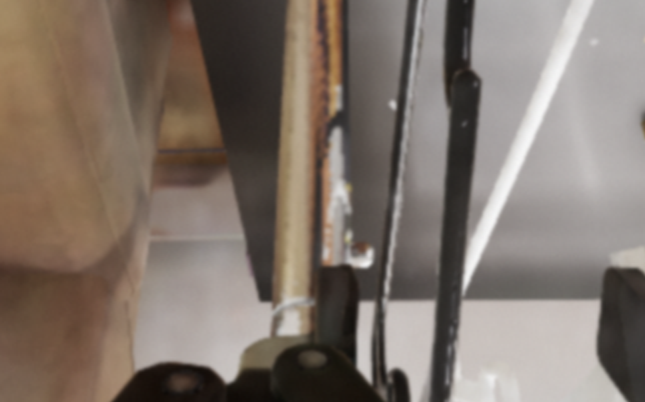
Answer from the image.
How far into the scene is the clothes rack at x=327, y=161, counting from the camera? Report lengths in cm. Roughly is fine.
27 centimetres
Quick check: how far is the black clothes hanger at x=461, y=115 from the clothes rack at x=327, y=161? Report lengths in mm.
95 millimetres
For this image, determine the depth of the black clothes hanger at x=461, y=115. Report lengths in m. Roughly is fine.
0.18 metres
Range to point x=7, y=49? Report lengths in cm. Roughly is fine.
55 centimetres
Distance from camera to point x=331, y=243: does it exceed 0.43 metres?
no
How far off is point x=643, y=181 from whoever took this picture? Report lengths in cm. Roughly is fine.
70 centimetres
